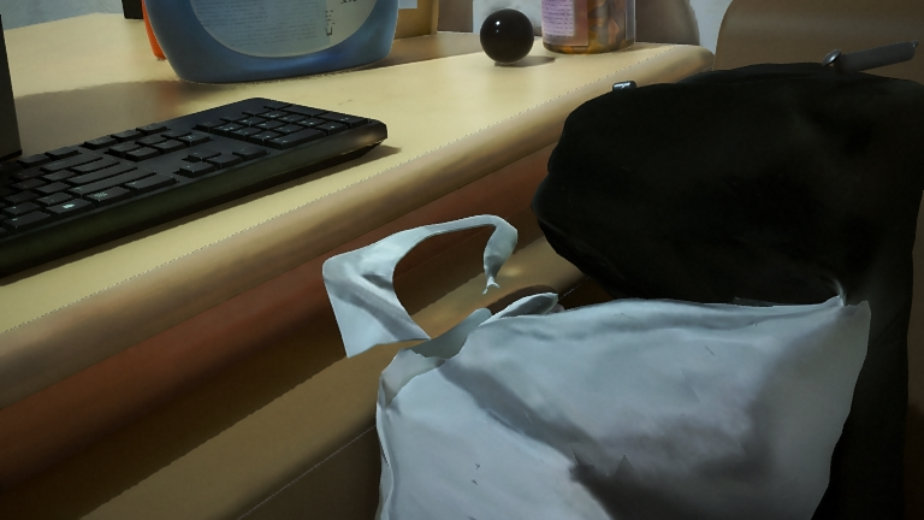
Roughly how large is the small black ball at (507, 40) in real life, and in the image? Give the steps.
Real size ≈ 4.7 cm
Endpoints: (507, 8), (507, 63)
Size in the image = 63 - 8 = 55 px
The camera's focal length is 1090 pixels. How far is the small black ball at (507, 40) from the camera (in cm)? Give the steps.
Distance = focal length × real size / size in the image = 1090 × 4.7 / 55 = 93.1 cm
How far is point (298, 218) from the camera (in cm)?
61.0
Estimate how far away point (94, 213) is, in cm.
57.6
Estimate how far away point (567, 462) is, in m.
0.46
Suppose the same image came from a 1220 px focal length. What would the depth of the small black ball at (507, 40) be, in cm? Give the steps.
Distance = focal length × real size / size in the image = 1220 × 4.7 / 55 = 104.3 cm
